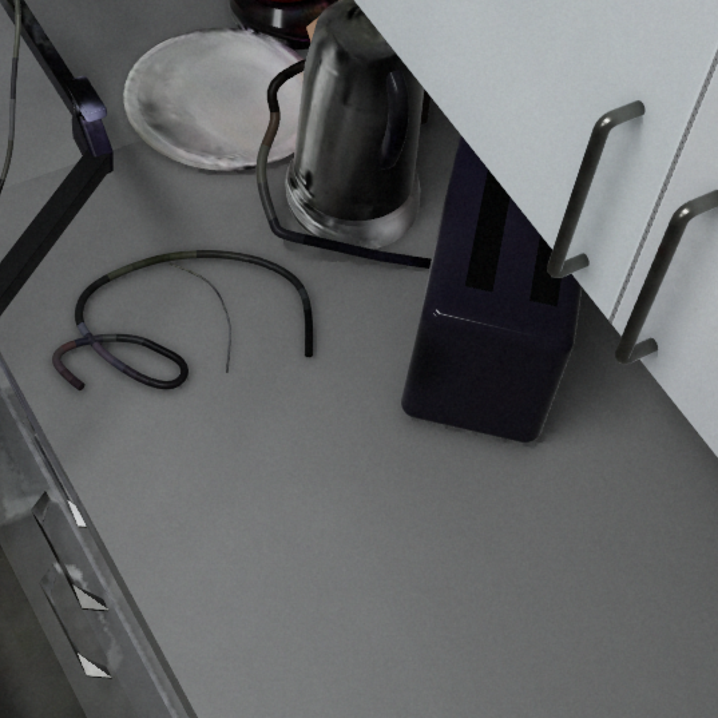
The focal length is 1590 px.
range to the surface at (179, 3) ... 2.0 meters.
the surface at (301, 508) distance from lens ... 1.6 meters.
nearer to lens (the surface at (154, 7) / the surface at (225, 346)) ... The surface at (225, 346).
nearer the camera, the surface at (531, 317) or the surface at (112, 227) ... The surface at (531, 317).
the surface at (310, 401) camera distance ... 1.7 meters.
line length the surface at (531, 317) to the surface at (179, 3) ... 0.7 meters.
